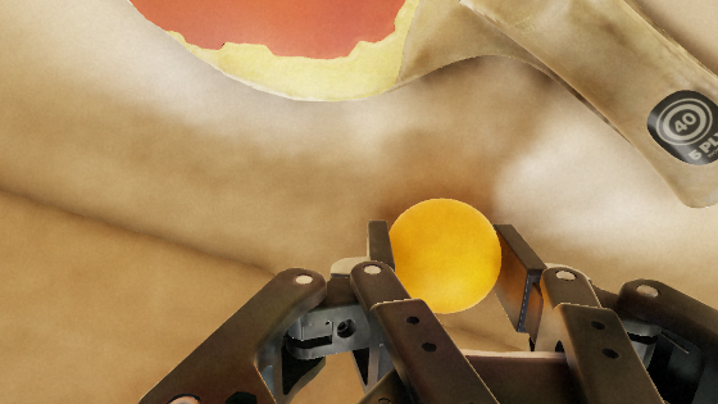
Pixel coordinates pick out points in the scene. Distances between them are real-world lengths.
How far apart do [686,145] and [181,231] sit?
7.27 inches

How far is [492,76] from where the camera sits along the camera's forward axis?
152 millimetres

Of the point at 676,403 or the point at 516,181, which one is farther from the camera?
the point at 516,181

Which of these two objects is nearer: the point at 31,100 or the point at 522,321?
the point at 522,321

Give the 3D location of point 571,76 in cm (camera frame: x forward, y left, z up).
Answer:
(13.1, -6.0, 3.6)

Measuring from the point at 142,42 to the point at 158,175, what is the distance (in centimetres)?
5.2

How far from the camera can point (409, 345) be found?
0.286ft

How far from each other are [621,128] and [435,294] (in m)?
0.07

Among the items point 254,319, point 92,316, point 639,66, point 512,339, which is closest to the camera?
point 254,319

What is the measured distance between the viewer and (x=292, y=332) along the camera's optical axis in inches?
4.65

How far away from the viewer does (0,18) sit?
156 mm

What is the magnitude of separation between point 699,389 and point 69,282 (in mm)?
195

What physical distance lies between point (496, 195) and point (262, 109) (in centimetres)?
9.3

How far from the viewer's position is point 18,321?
14.8cm

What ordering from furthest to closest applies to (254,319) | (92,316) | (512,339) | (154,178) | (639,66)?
(512,339) > (154,178) > (92,316) > (639,66) > (254,319)

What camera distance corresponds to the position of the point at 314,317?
0.381 feet

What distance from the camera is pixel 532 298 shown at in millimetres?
133

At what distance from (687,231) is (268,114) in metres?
0.16

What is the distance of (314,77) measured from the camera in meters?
0.14

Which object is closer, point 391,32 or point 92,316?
point 391,32

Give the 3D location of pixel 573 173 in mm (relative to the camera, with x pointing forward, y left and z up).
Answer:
(167, -77, 10)

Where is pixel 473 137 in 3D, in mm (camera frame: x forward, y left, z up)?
(163, -41, 23)

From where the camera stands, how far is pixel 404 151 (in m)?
0.17
